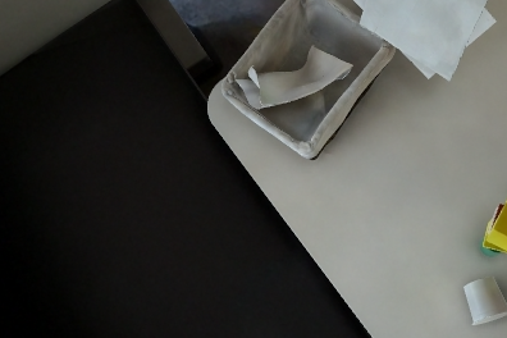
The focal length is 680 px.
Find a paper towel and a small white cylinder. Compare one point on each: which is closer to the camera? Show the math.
Paper towel: pixel (405, 10), depth ≈ 71.3 cm
Small white cylinder: pixel (483, 292), depth ≈ 78.7 cm
Depths: 71.3 < 78.7
Closer to the camera: paper towel
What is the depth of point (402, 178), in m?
0.86
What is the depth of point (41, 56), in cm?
125.7
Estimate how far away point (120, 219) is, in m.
1.17
